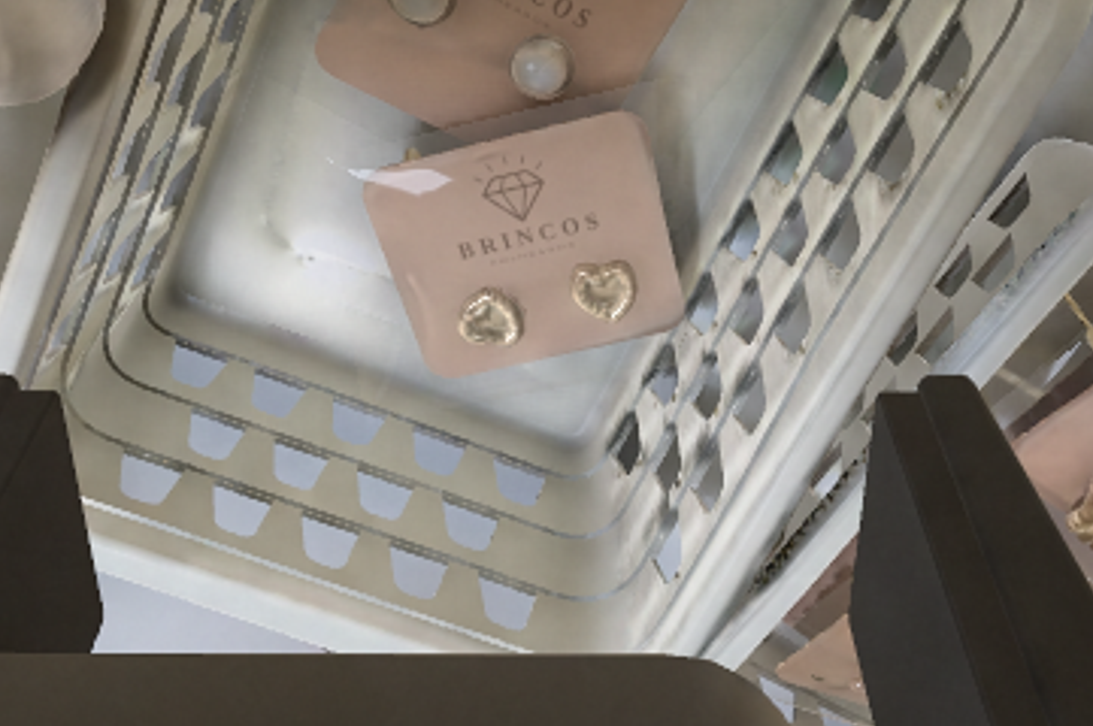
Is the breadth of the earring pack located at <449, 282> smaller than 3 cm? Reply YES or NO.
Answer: NO
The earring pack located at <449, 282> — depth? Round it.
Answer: About 25 cm
